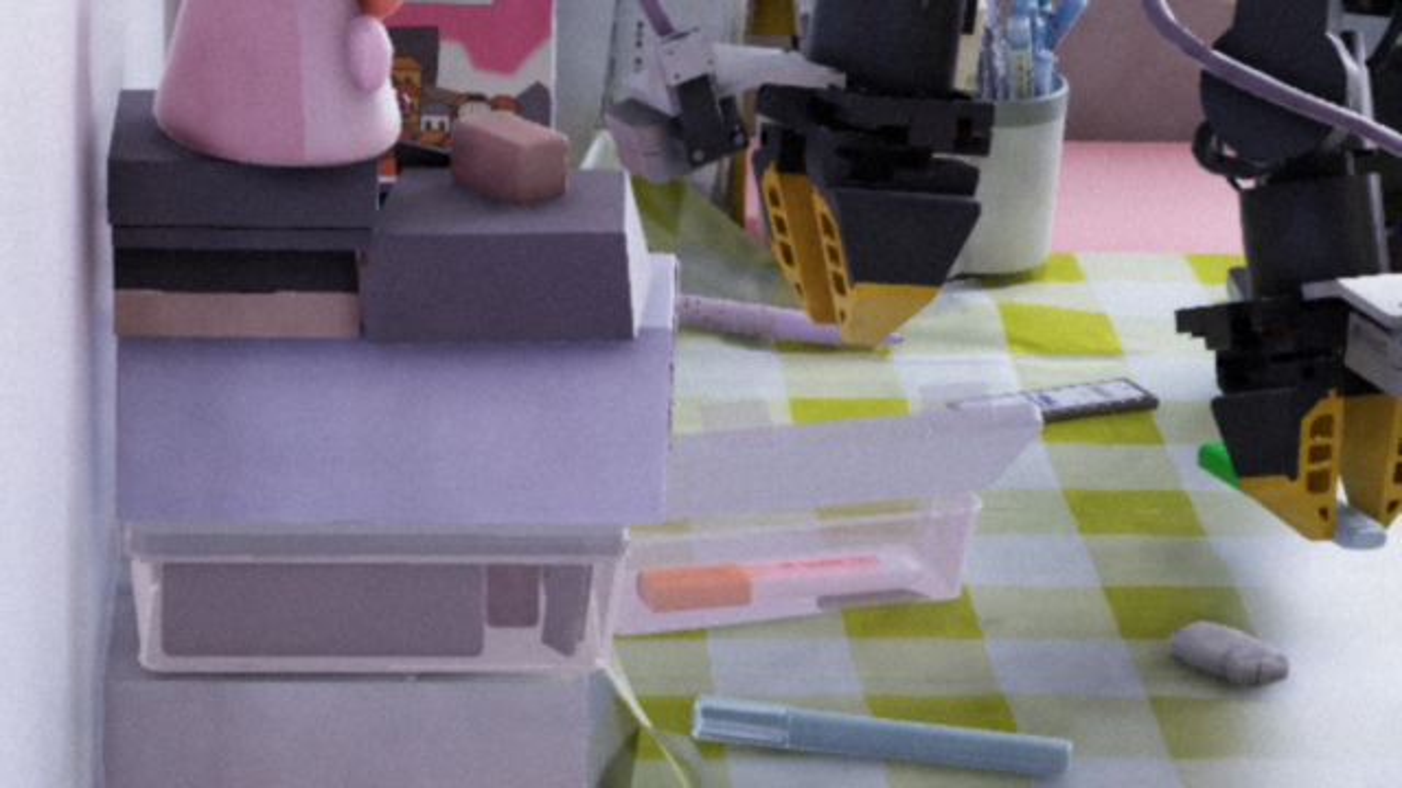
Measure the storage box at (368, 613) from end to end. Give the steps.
Actual size ≈ 15.6 cm
Endpoints: (135, 617), (617, 610)
Size in pixels = √((617 − 135)² + (617 − 610)²) = 482 px
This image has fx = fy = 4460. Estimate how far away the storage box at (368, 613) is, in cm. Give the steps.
Depth = focal length × actual size / size in pixels = 4460 × 15.6 / 482 = 144.3 cm
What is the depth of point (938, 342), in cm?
207.7
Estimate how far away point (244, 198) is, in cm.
138.6
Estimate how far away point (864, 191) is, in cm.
164.3
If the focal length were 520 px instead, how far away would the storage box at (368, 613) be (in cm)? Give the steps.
Depth = focal length × actual size / size in pixels = 520 × 15.6 / 482 = 16.8 cm
